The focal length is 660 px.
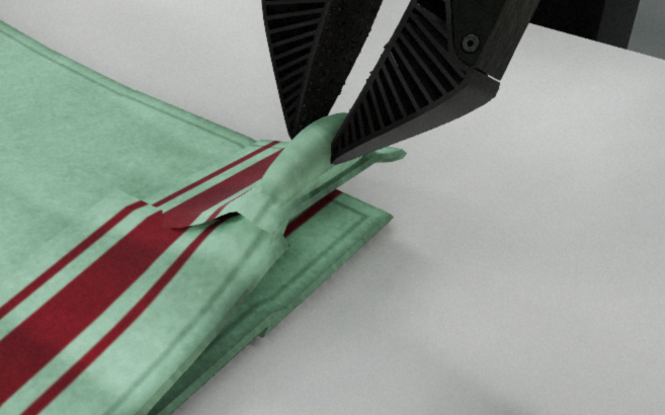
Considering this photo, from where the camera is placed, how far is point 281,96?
0.652 ft

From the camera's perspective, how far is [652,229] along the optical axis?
0.825ft

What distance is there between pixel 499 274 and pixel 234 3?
0.934 ft

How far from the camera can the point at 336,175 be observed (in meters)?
0.21

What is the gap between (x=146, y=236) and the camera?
0.734 ft

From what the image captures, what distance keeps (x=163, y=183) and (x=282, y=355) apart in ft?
0.30

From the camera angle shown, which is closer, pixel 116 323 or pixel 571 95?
pixel 116 323

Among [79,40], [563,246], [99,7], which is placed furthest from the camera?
[99,7]

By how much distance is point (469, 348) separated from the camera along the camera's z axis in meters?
0.21

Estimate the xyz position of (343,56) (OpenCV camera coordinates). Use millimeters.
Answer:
(4, -47, 204)

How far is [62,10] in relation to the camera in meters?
0.42

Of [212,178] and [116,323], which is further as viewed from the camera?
[212,178]

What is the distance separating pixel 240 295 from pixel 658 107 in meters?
0.24

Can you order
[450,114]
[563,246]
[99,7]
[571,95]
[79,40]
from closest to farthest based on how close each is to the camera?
[450,114], [563,246], [571,95], [79,40], [99,7]

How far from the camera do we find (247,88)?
1.127ft

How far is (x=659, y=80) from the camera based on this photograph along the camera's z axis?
0.35 m

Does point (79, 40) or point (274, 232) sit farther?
point (79, 40)

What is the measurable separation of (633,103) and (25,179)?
28.4 cm

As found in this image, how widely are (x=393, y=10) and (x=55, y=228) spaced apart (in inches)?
10.51

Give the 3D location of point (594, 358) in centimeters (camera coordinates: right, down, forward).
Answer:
(8.2, 4.7, 20.5)

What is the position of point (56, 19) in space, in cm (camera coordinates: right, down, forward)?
(-16.9, -11.6, 41.4)

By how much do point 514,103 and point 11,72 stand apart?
25.3cm

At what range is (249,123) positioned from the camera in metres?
0.32
